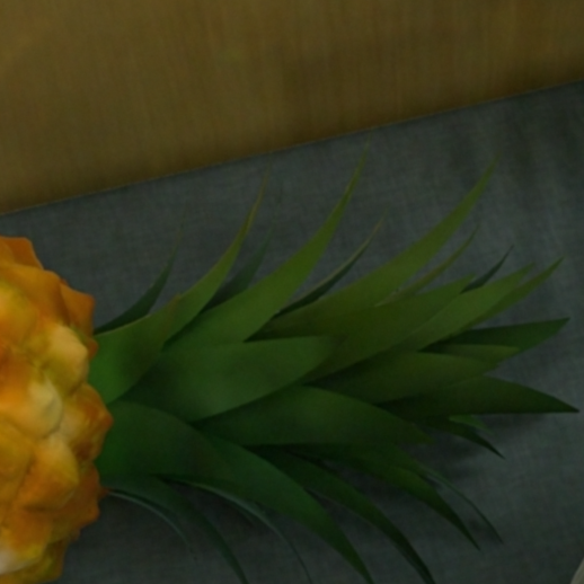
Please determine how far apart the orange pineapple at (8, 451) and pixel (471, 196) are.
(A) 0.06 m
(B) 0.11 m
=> B
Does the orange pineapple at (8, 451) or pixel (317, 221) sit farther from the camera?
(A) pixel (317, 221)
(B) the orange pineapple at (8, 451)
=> A
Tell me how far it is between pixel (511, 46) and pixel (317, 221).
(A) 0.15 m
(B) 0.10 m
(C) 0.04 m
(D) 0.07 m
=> D
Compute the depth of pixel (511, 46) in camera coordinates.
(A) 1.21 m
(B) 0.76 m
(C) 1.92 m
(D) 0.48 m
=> D
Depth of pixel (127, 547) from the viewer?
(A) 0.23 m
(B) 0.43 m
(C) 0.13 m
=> B
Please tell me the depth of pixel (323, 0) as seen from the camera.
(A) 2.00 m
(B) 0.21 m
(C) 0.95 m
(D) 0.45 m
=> D
